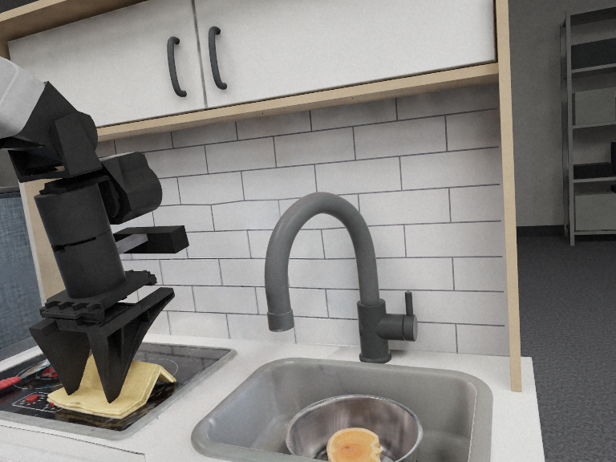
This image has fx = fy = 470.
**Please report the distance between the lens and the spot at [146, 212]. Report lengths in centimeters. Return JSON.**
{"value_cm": 52.2}

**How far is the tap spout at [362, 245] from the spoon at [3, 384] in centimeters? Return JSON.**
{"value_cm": 42.6}

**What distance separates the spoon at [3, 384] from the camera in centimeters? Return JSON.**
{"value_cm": 51.8}

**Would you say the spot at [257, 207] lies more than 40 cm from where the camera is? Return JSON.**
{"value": true}

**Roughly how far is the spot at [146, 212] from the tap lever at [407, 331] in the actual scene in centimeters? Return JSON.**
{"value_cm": 31.5}

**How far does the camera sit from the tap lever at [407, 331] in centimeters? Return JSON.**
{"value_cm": 48.9}

